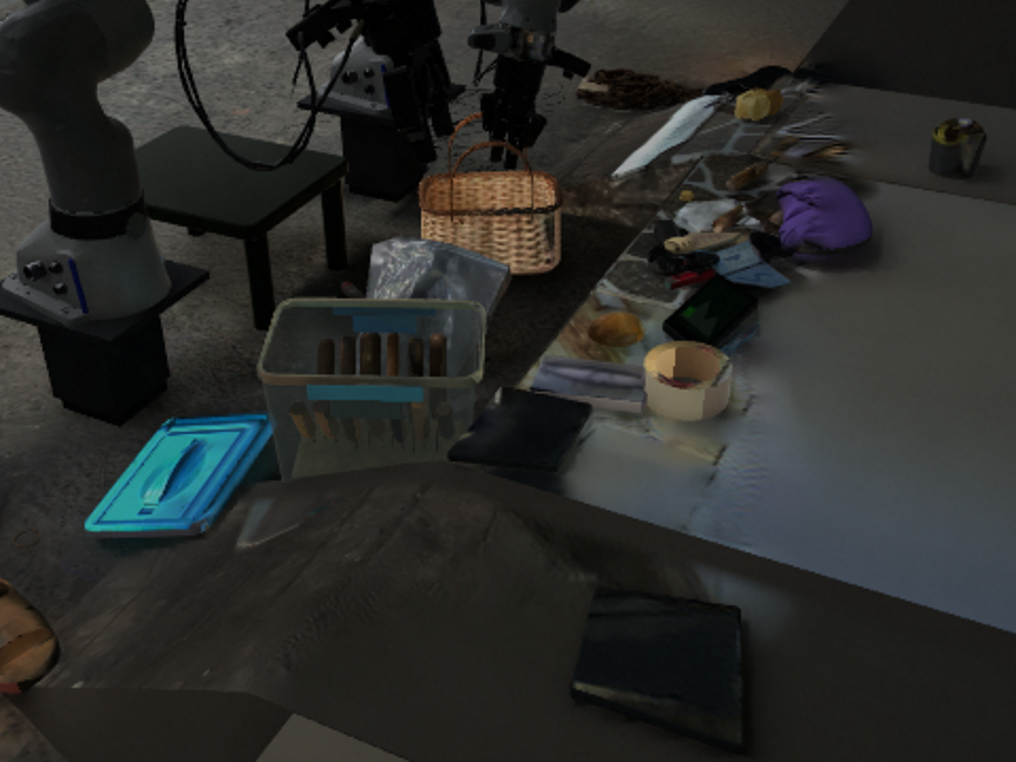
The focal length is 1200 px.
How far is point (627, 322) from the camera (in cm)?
147.1
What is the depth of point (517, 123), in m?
1.885
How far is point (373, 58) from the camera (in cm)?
207.3
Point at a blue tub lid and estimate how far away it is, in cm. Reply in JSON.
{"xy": [210, 449], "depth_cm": 154.1}
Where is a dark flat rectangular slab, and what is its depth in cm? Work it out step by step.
Position in the image: (697, 644)
Opposite edges: (582, 640), (742, 682)
Span in pixels = sqrt((742 - 582)**2 + (682 - 640)**2) = 165 px
Actual span ~ 14.1 cm
Distance from the camera = focal length * actual span / span in pixels = 1200 * 14.1 / 165 = 102.5 cm
